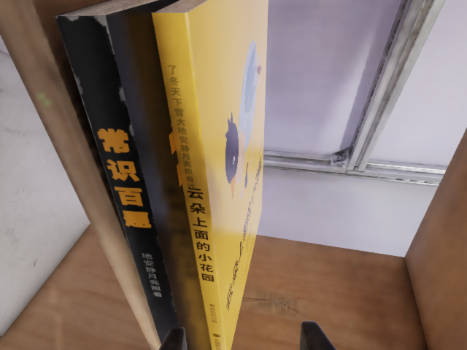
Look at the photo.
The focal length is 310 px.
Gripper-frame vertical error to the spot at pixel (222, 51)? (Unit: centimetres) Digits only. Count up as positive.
7.9
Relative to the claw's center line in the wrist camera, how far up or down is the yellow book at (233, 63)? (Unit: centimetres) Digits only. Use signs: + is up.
7.3
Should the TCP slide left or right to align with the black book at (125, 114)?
left
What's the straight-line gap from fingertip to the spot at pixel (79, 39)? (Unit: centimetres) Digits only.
9.2
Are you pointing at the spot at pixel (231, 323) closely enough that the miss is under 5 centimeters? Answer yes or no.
No
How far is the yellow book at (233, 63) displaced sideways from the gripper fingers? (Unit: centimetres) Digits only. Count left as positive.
0.2
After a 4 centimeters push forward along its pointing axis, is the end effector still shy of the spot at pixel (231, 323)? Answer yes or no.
Yes
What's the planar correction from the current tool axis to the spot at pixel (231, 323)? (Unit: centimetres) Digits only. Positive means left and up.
(0.3, -8.8)
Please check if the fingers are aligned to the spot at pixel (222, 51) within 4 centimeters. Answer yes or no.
No
